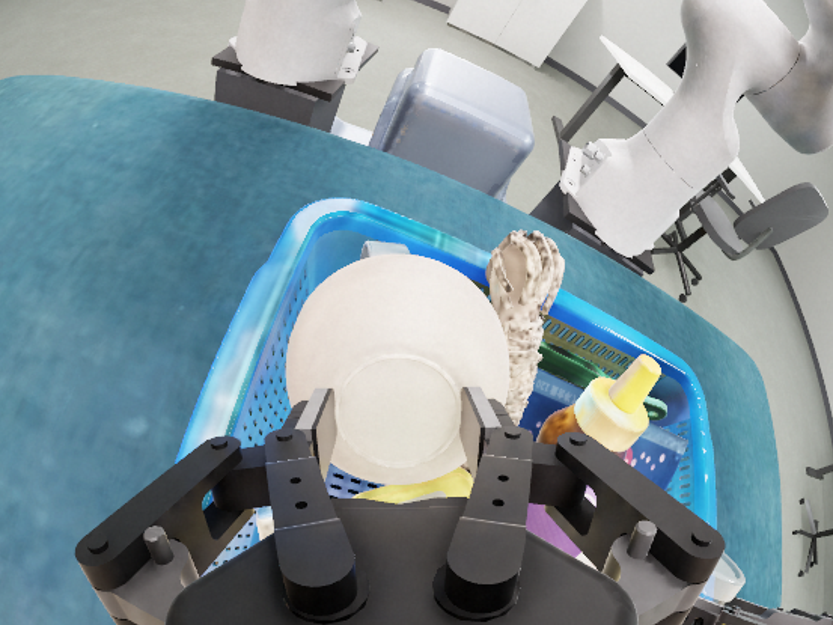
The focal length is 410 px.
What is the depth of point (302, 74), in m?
0.397
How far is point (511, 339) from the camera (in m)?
0.216
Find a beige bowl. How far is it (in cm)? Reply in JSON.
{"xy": [371, 347], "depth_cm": 15.1}
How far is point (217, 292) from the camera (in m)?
0.279
